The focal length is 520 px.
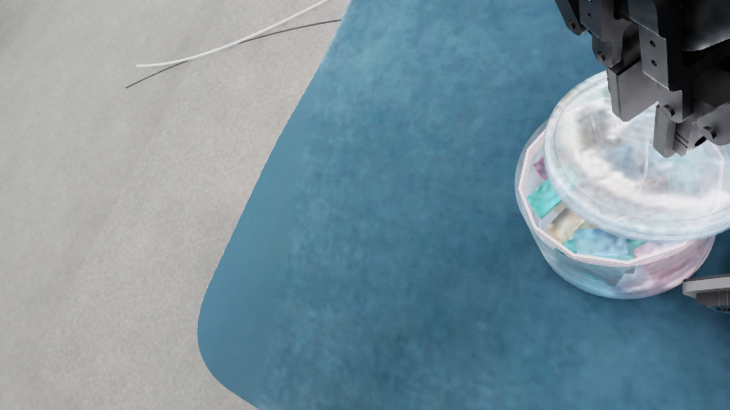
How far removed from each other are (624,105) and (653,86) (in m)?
0.01

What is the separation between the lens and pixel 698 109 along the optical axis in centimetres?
18.4

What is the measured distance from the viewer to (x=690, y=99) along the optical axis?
0.18m

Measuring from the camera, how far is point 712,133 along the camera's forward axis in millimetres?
174

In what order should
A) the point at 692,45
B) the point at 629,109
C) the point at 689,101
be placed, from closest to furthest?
the point at 692,45
the point at 689,101
the point at 629,109

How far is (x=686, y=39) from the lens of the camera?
0.16 m

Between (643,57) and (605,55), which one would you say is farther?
(605,55)

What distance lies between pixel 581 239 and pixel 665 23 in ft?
0.47

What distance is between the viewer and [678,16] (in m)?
0.15

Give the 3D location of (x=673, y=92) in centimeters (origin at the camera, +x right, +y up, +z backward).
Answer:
(10.8, 3.9, -18.1)

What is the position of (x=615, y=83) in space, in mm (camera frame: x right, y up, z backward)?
(107, 52, -221)

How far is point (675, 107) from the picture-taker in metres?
0.19

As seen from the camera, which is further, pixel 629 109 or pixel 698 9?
pixel 629 109

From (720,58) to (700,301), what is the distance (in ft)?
0.44

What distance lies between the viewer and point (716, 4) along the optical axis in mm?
136

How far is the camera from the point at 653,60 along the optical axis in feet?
0.55

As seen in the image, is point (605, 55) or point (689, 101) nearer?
point (689, 101)

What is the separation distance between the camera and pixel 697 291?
9.97 inches

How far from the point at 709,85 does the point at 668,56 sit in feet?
0.11

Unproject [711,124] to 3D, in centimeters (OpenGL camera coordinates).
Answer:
(11.6, 2.7, -17.3)

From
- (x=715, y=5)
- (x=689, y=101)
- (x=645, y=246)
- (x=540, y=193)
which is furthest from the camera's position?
(x=540, y=193)

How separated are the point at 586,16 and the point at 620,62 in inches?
1.38

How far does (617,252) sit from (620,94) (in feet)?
0.27
